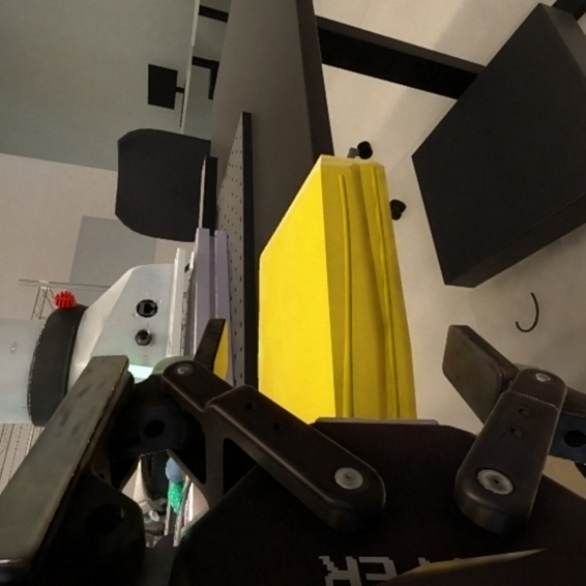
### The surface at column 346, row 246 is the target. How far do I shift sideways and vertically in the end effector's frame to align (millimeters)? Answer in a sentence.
To line the gripper up with the surface at column 346, row 246 in its own frame, it should move 16mm right and 21mm up.

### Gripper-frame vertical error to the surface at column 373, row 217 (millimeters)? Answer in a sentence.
The TCP, moving up or down in the gripper's frame to center on the surface at column 373, row 217, needs to go 34mm up.

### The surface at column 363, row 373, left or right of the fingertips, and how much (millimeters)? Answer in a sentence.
Lining my fingers up with the surface at column 363, row 373 takes a sideways move of 20mm right.

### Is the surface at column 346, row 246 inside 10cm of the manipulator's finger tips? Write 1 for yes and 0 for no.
1

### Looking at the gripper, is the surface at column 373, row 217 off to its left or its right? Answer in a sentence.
Relative to the gripper, the surface at column 373, row 217 is on the right.

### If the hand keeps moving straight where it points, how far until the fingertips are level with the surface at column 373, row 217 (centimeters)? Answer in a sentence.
Along where the gripper points, the separation between its tips and the surface at column 373, row 217 is 8.3cm.

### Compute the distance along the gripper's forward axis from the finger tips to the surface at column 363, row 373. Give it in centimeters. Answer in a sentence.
The along-axis distance from the fingertips to the surface at column 363, row 373 works out to 2.0cm.

